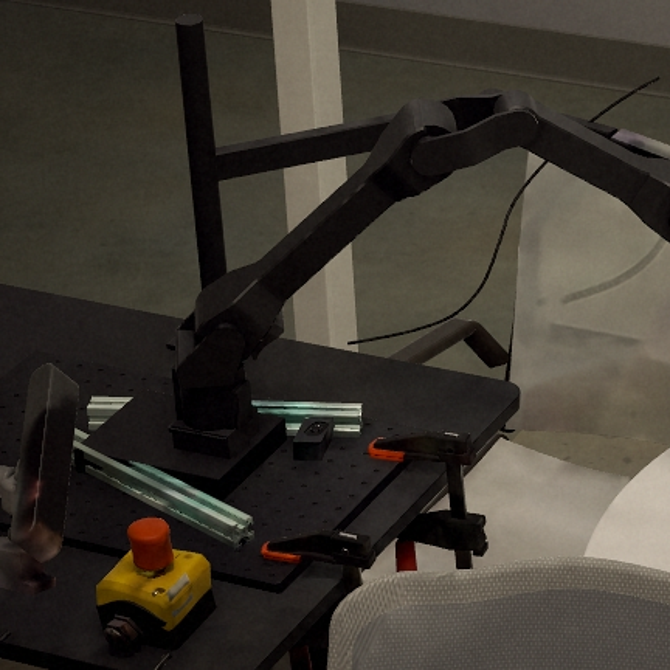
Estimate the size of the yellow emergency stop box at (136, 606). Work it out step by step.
Physical span ≈ 10.9 cm
Opposite edges: (106, 640), (186, 552)
Apparent span = √((186 - 106)² + (640 - 552)²) = 119 px
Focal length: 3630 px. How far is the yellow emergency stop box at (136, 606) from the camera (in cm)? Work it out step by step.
Depth = focal length · physical span / apparent span = 3630 · 10.9 / 119 = 332.5 cm
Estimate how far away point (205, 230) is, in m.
3.650
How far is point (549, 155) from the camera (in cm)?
333.6
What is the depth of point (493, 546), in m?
4.123
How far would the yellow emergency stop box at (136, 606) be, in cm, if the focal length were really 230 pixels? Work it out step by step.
Depth = focal length · physical span / apparent span = 230 · 10.9 / 119 = 21.1 cm
